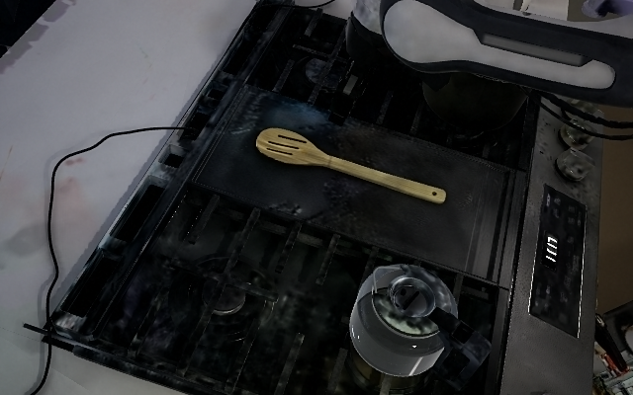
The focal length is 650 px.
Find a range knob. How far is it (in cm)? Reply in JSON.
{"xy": [571, 159], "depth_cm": 106.0}
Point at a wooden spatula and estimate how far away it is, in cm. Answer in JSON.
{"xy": [273, 143], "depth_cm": 100.2}
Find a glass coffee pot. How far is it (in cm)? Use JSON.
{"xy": [416, 341], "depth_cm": 73.0}
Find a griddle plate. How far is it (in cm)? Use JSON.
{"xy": [371, 219], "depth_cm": 93.8}
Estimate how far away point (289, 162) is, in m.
0.973
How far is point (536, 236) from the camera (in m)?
0.979
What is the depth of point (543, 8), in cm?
136.8
